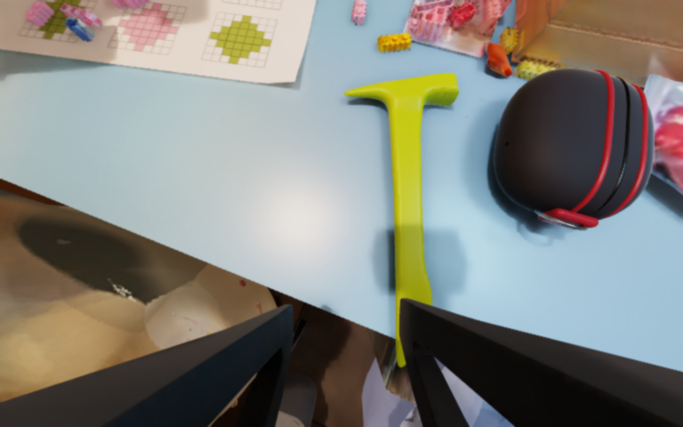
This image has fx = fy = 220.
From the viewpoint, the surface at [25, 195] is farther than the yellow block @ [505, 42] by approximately 654 millimeters.
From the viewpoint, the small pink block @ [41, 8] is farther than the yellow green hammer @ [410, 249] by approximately 40 millimeters.
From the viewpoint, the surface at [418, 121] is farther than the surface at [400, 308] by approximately 52 millimeters.
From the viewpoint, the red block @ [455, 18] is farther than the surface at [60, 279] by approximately 27 millimeters.
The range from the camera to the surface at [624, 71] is 135 millimeters.
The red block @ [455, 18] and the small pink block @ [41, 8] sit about 295 millimeters from each other.
